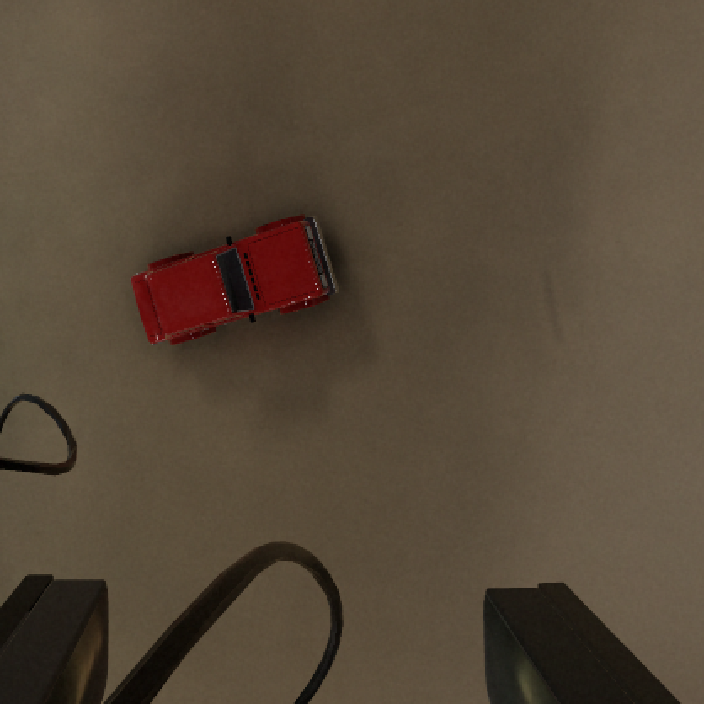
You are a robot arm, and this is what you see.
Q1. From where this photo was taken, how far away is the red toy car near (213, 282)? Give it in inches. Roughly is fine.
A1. 15 inches

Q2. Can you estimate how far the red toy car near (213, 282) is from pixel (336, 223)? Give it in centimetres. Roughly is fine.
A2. 7 centimetres

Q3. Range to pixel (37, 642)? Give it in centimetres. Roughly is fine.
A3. 12 centimetres

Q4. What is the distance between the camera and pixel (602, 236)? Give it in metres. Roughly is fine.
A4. 0.36 metres

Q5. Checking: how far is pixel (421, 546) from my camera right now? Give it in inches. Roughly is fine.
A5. 16 inches

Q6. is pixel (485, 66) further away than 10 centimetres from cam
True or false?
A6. true

